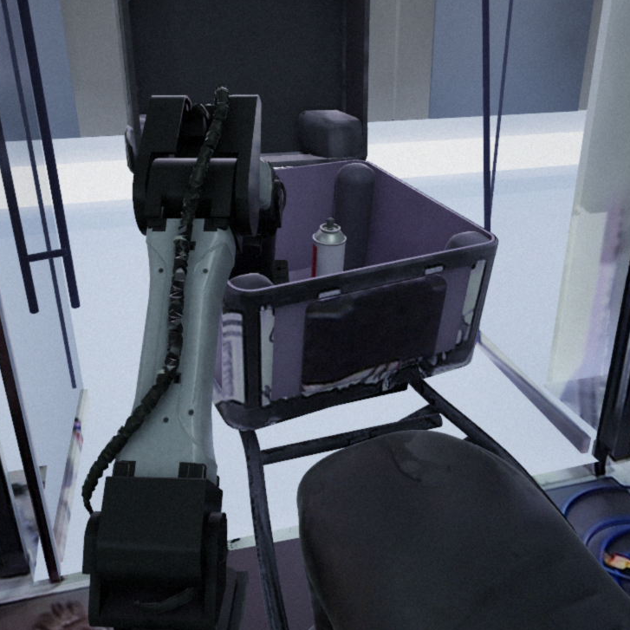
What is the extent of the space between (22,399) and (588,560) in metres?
1.30

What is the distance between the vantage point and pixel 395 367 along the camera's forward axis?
0.88 m

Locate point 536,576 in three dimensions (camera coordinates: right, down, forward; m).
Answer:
(0.233, 0.275, 0.706)

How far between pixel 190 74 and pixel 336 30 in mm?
267

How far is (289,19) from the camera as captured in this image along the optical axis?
110.1 centimetres

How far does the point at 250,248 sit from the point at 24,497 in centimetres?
164.1

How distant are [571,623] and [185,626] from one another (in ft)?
1.41

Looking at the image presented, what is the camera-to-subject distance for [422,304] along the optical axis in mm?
848

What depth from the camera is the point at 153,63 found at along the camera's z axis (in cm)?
103.3

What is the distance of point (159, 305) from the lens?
1.599ft

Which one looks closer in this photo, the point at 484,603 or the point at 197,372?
the point at 197,372

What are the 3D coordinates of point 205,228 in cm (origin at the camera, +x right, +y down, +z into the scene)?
(-8.2, -6.5, 50.7)

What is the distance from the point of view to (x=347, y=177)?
1.12 metres

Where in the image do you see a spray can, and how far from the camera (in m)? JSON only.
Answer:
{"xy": [329, 247], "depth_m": 1.025}

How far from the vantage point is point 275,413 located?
841mm

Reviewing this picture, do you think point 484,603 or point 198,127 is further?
point 484,603

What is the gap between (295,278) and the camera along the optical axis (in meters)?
1.18

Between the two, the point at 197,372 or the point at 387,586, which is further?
the point at 387,586
